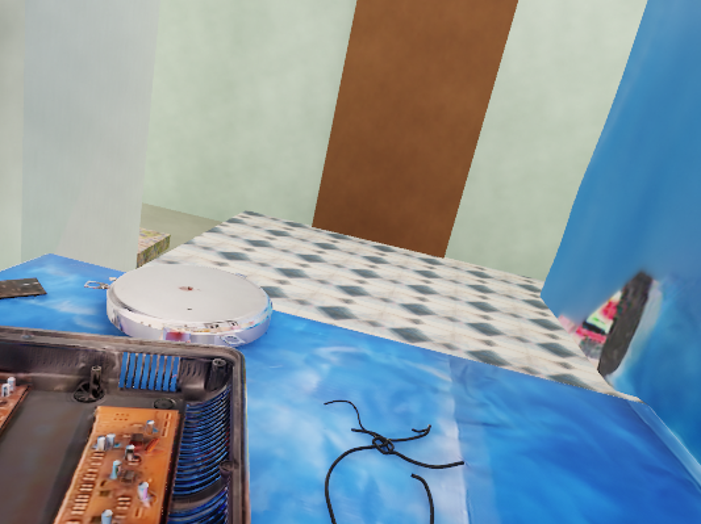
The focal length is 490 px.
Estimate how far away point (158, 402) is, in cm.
41.9
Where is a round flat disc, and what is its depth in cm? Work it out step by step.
Position in the image: (141, 298)
Opposite edges: (106, 295), (272, 312)
Span in pixels = √((272 - 106)² + (312 - 295)²) = 167 px
Real span ≈ 18.6 cm
Depth = focal length × real span / span in pixels = 490 × 18.6 / 167 = 54.6 cm
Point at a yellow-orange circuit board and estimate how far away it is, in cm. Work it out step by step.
Position in the image: (113, 474)
Opposite edges: (78, 461), (168, 475)
Span in pixels = √((168 - 78)² + (475 - 461)²) = 91 px
Real span ≈ 6.1 cm
Depth = focal length × real span / span in pixels = 490 × 6.1 / 91 = 32.8 cm
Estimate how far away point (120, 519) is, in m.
0.300
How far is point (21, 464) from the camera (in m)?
0.329
